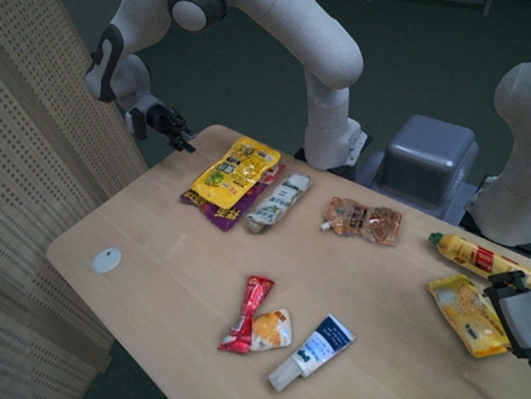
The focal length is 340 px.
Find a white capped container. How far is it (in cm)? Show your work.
Location: (328, 330)
Edge pixels: (309, 338), (330, 358)
Size in the image = √((330 − 309)² + (358 − 338)²) = 29 px
Real size ≈ 5.4 cm
Depth = focal length × real size ÷ size in the image = 340 × 5.4 ÷ 29 = 63.3 cm
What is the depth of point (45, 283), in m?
1.13
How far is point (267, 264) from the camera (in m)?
0.83
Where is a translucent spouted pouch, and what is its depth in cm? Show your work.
Location: (344, 222)
Edge pixels: (325, 210), (399, 229)
Size in the image = √((399 − 325)² + (229 − 210)²) = 76 px
Real size ≈ 18.7 cm
Depth = focal length × real size ÷ size in the image = 340 × 18.7 ÷ 76 = 83.7 cm
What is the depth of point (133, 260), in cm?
89.4
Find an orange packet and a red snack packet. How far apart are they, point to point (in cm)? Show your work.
Orange packet: at (274, 327), depth ≈ 70.9 cm
Red snack packet: at (233, 341), depth ≈ 69.8 cm
Offset in the image plane ≈ 8.8 cm
Depth offset = 70.9 − 69.8 = 1.1 cm
Total distance = √(offset in the image plane² + depth offset²) = √(8.8² + 1.1²) = 8.9 cm
